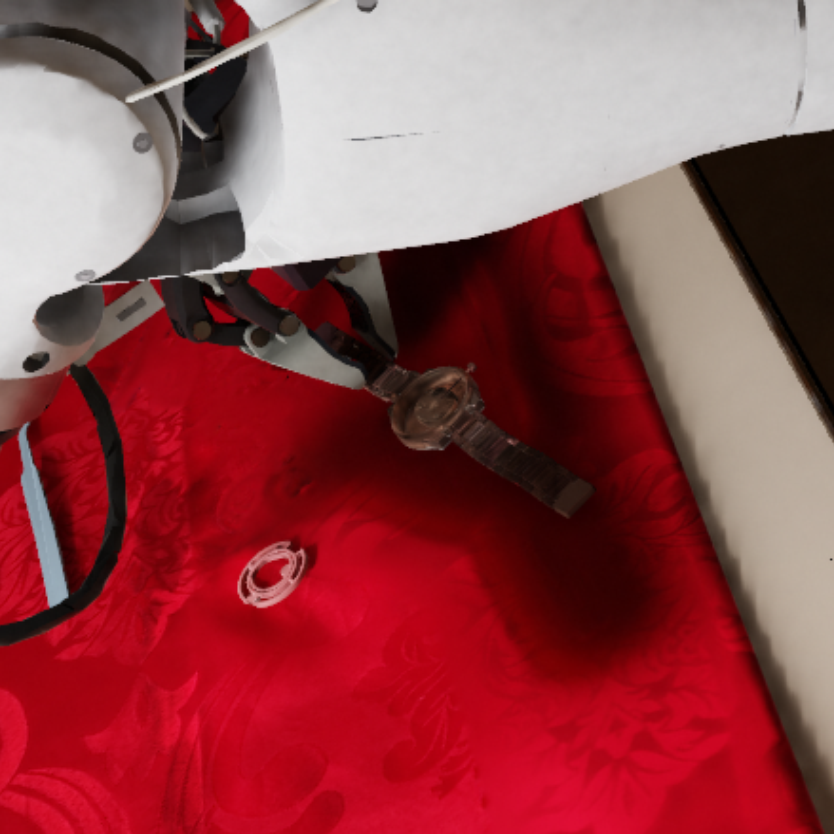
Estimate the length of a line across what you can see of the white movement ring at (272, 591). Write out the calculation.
Physical size ≈ 2.7 cm
Edges: (245, 602), (294, 552)
Size in pixels = √((294 − 245)² + (602 − 552)²) = 70 px
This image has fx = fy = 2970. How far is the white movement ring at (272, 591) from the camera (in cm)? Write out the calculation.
Depth = focal length × physical size ÷ size in pixels = 2970 × 2.7 ÷ 70 = 114.6 cm
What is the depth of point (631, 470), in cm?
108.1
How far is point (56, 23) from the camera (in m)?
0.73
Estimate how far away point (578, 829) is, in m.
0.98
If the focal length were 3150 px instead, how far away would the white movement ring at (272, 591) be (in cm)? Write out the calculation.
Depth = focal length × physical size ÷ size in pixels = 3150 × 2.7 ÷ 70 = 121.5 cm
